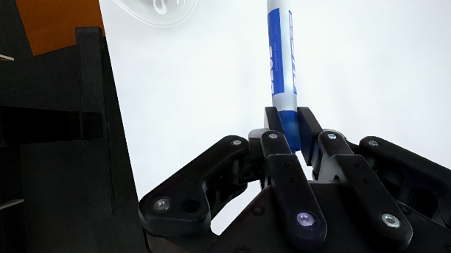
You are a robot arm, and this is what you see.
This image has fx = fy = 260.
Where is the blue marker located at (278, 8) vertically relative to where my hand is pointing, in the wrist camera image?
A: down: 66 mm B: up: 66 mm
B
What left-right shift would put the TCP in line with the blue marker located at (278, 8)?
left: 3 mm
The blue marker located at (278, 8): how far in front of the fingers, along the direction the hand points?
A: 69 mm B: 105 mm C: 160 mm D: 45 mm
D
